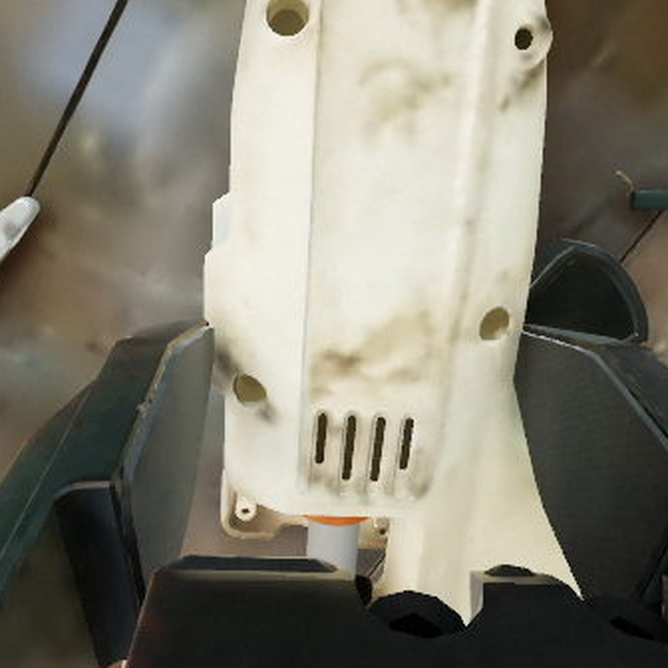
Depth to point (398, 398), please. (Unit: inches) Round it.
4 in
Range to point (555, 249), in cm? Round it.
15 cm
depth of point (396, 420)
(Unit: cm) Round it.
10 cm
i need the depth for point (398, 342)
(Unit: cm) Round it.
9 cm
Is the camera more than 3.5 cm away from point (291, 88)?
yep
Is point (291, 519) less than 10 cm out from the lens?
nope
